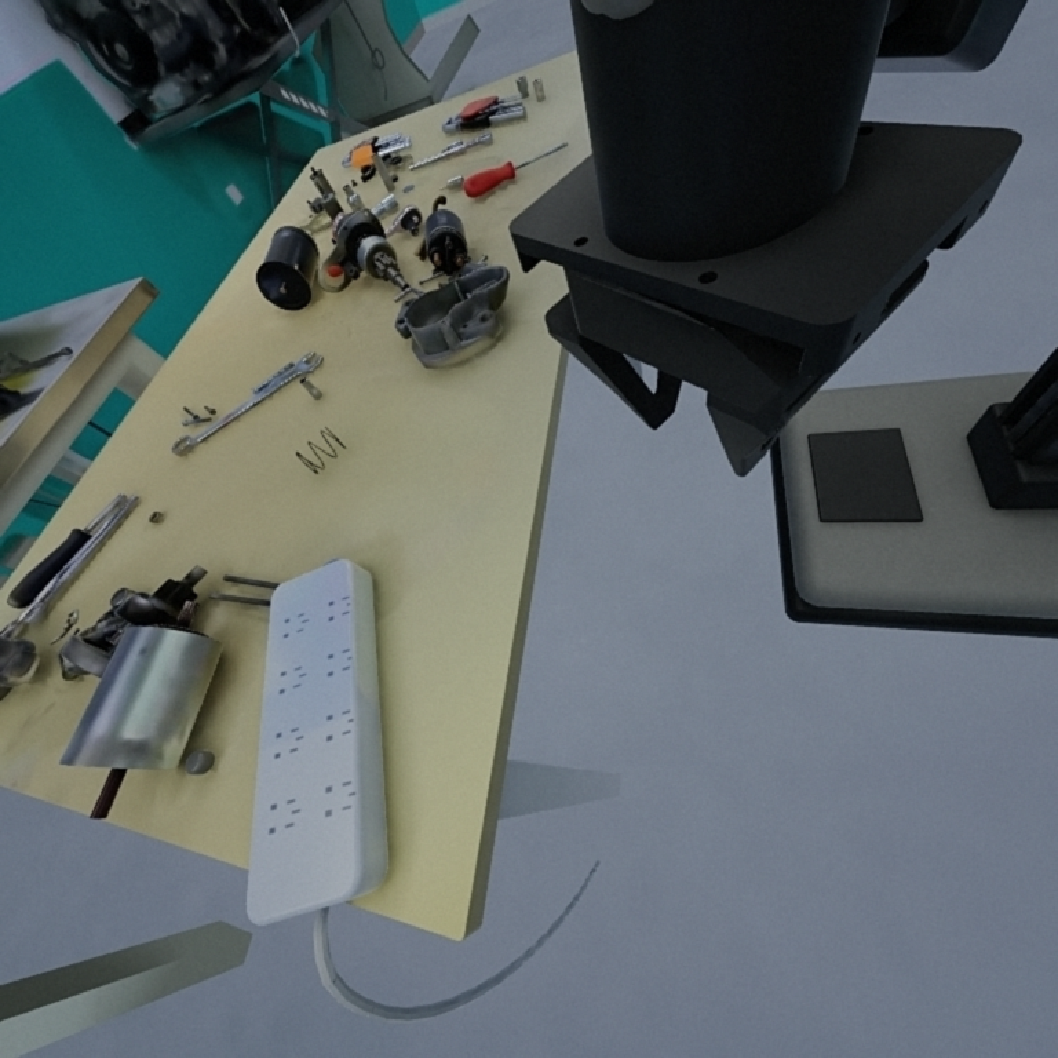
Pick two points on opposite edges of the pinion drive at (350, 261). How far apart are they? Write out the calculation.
True size ≈ 10.7 cm
Edges: (316, 275), (391, 246)
Size in pixels = √((391 − 316)² + (275 − 246)²) = 80 px
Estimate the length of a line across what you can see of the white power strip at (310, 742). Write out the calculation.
True size ≈ 8.0 cm
Edges: (260, 739), (381, 748)
Size in pixels = √((381 − 260)² + (748 − 739)²) = 121 px
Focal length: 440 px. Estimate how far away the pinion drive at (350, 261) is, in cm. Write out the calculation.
Distance = focal length × true size ÷ size in pixels = 440 × 10.7 ÷ 80 = 58.9 cm
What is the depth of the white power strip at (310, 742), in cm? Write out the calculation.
Distance = focal length × true size ÷ size in pixels = 440 × 8.0 ÷ 121 = 29.1 cm
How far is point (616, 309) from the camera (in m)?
0.124
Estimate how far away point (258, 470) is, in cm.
47.9
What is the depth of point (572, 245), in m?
0.120
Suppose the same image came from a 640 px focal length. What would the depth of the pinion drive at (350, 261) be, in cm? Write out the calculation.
Distance = focal length × true size ÷ size in pixels = 640 × 10.7 ÷ 80 = 85.6 cm
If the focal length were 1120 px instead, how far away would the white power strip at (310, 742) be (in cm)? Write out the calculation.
Distance = focal length × true size ÷ size in pixels = 1120 × 8.0 ÷ 121 = 74.0 cm
